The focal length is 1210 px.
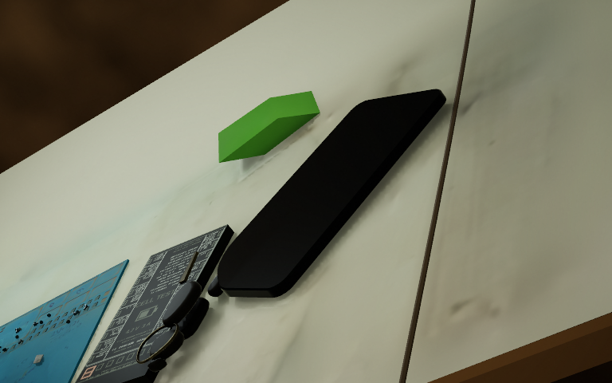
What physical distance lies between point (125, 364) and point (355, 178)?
184mm

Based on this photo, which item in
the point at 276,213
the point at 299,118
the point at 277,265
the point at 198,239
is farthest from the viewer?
the point at 299,118

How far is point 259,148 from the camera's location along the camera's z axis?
91.5 centimetres

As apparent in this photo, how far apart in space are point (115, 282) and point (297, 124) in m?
0.181

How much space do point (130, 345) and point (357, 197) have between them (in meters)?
0.176

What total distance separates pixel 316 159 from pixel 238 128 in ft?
0.520

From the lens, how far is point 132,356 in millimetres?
757

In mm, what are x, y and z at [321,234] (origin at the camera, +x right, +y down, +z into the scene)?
(9, 26, 721)

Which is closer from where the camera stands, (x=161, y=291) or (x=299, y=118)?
(x=161, y=291)

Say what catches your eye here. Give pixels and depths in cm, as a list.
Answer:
- black phone (333, 167): 78.0 cm
- green angular block (261, 124): 91.9 cm

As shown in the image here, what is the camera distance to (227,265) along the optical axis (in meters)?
0.762

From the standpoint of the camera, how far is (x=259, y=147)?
91.5 centimetres

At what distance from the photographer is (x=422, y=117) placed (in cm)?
76.4

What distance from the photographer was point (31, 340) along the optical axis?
91.0cm

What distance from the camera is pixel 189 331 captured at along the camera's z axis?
73.8cm

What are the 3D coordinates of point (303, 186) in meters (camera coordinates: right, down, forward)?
(-0.002, -0.003, 0.784)

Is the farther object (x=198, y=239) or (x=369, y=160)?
(x=198, y=239)

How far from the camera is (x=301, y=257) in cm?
71.5
